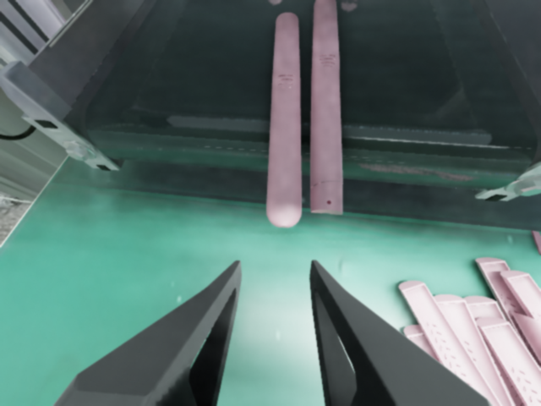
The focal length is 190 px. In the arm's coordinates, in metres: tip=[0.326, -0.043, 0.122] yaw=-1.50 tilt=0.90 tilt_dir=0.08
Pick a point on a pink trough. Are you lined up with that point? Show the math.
Pink trough: pixel (506, 348)
Spot straight below the gripper: (276, 282)
Offset right in the picture ≈ 0.213 m
Offset up in the picture ≈ -0.046 m
Picture right, in the arm's axes = (cos(yaw), sin(yaw)) = (cos(-1.50), sin(-1.50)) = (0.071, -0.997)
Picture up, in the arm's axes = (-sin(yaw), cos(yaw)) = (0.997, 0.071)
Move = offset right * picture right + offset up * picture up = 0.213 * (0.071, -0.997) + (-0.046) * (0.997, 0.071) = (-0.031, -0.216) m
New position = tip + move = (0.326, -0.043) + (-0.031, -0.216) = (0.295, -0.259) m
Distance to move = sqrt((-0.031)^2 + (-0.216)^2) = 0.218 m
Lined up (within 0.02 m)? 0.218 >= 0.02, so no
